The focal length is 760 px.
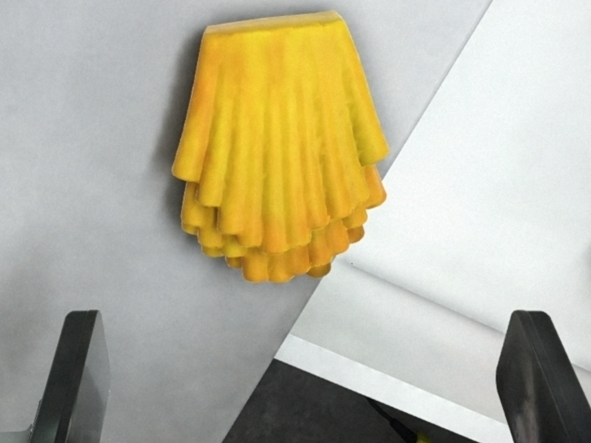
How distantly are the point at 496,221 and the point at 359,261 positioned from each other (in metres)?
0.071

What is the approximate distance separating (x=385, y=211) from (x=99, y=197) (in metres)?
0.207

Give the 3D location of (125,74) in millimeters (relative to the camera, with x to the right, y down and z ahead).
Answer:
(-43, -37, 188)

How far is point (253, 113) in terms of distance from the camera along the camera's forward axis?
0.566 ft

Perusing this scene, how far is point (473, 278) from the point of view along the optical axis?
0.402m

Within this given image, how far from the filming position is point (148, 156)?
198mm

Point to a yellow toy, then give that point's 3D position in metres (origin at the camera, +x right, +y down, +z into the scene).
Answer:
(305, 101), at (0.002, -0.027, 0.172)

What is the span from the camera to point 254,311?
0.716 ft

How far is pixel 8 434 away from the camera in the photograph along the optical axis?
0.120 meters

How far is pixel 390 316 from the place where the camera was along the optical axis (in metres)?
0.364

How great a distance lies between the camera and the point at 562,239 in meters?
0.395

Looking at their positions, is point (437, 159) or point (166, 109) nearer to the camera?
point (166, 109)

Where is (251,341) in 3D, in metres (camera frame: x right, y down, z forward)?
(-0.013, 0.036, 0.222)

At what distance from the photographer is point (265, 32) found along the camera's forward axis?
0.168m

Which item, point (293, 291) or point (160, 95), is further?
point (293, 291)

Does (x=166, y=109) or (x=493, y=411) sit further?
(x=493, y=411)

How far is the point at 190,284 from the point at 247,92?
0.066m

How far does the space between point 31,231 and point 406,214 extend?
0.221 m
